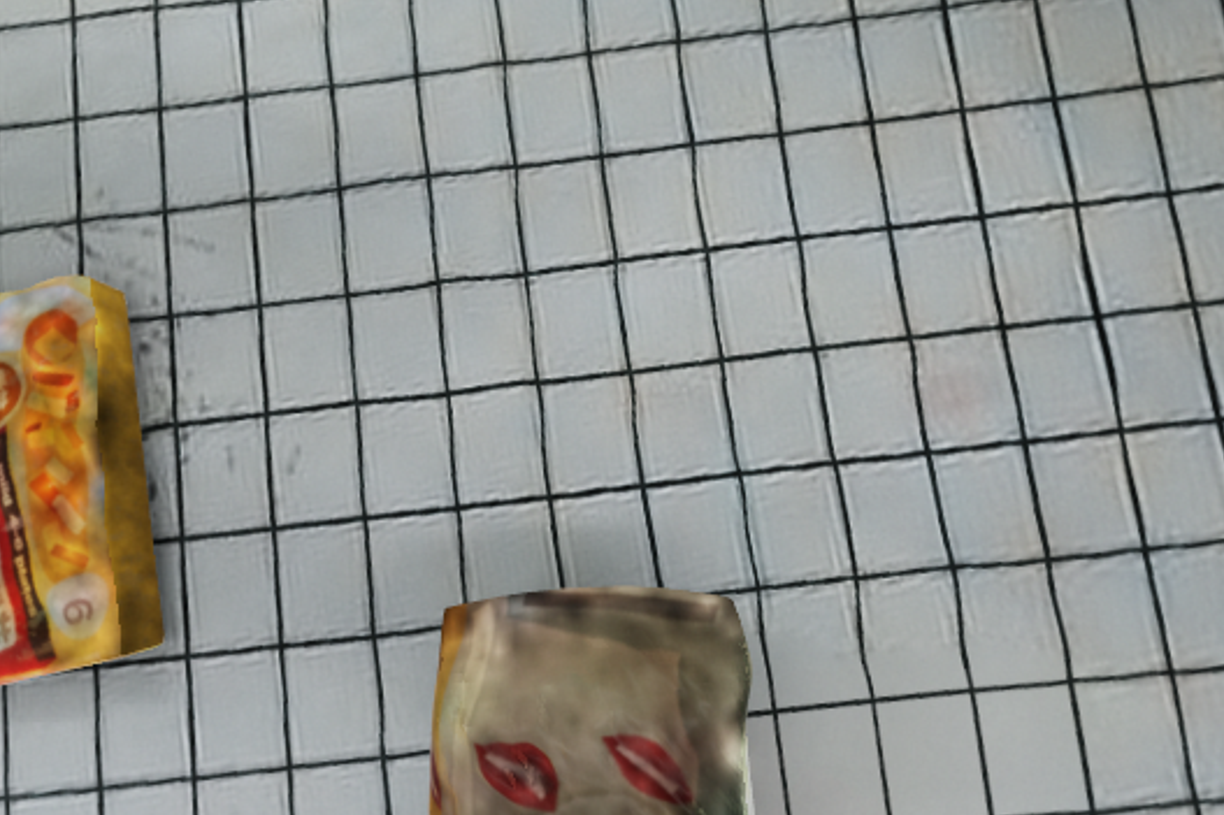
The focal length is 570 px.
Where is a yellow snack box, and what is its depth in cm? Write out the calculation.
Position in the image: (80, 518)
Endpoints: (3, 292), (47, 675)
Apparent span = sqrt((47 - 3)^2 + (675 - 292)^2) = 386 px
Physical span ≈ 15.3 cm
Distance = focal length * physical span / apparent span = 570 * 15.3 / 386 = 22.6 cm
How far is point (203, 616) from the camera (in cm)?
23.2
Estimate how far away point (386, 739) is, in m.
0.225
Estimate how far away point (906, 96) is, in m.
0.242
